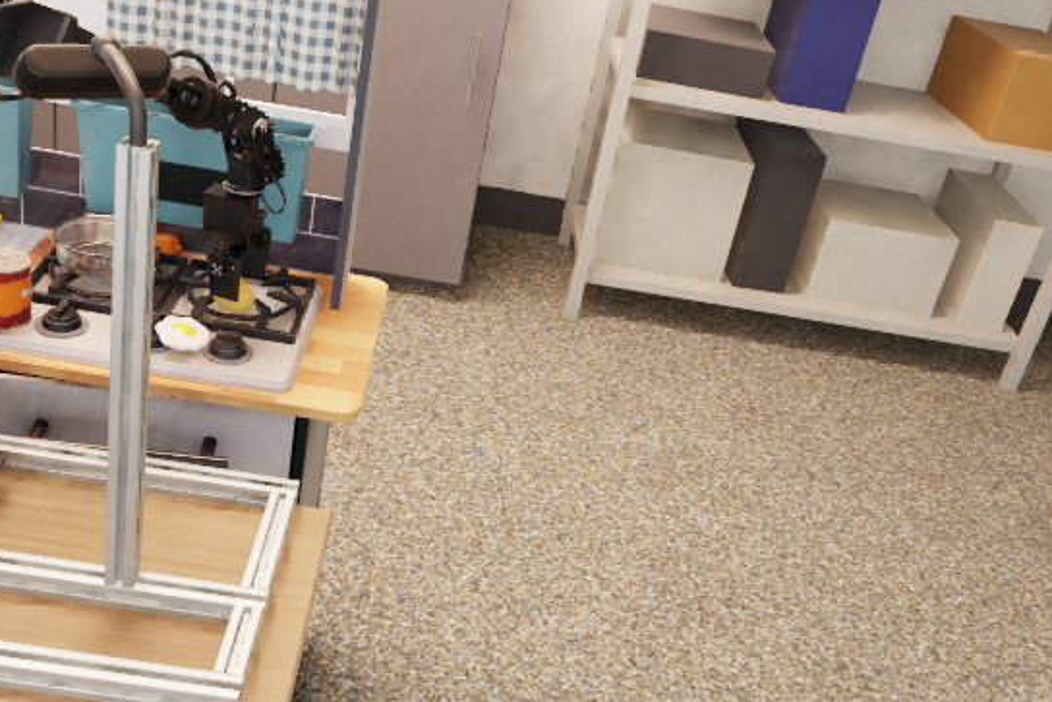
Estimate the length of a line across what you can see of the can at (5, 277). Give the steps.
True size ~ 7.4 cm
Edges: (4, 249), (7, 328)
Size in pixels = sqrt((7 - 4)**2 + (328 - 249)**2) = 79 px
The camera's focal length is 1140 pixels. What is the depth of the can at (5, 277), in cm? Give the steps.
Distance = focal length * true size / size in pixels = 1140 * 7.4 / 79 = 106.8 cm
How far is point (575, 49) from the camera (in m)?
2.690
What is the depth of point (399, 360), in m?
2.214
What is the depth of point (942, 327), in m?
2.523
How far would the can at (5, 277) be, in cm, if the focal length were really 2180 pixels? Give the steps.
Distance = focal length * true size / size in pixels = 2180 * 7.4 / 79 = 204.2 cm
